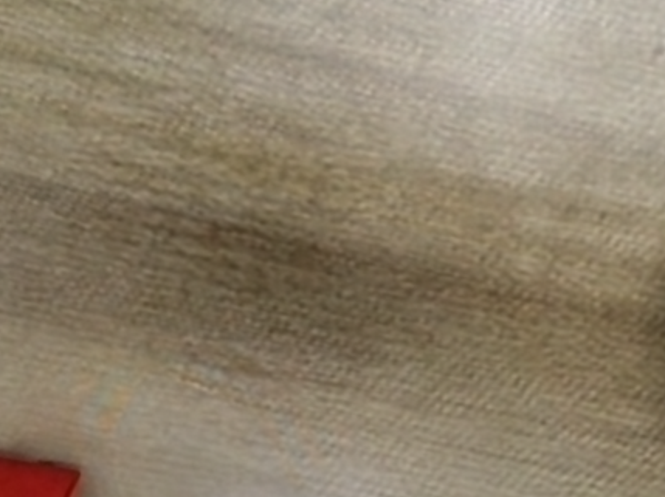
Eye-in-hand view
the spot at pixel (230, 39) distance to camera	172 mm
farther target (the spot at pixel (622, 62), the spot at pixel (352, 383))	the spot at pixel (352, 383)
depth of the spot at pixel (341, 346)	205 mm
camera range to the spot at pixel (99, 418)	217 mm
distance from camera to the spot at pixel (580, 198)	186 mm
